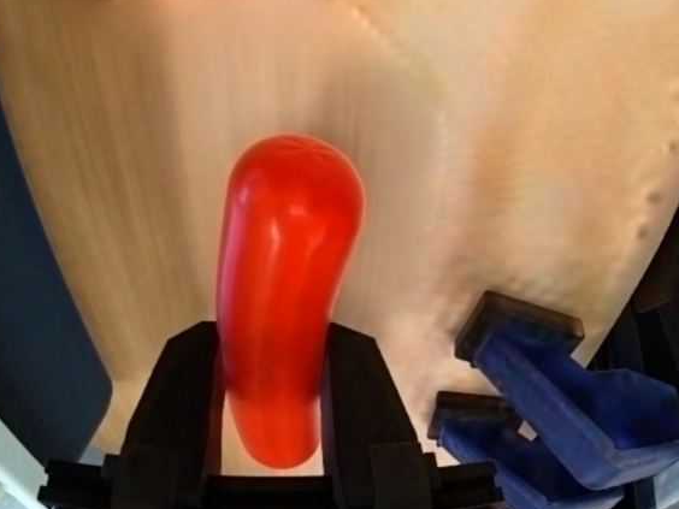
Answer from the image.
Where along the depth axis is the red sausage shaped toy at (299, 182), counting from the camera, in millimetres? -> 76 millimeters
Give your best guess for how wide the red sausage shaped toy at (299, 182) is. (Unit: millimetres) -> 26 millimeters
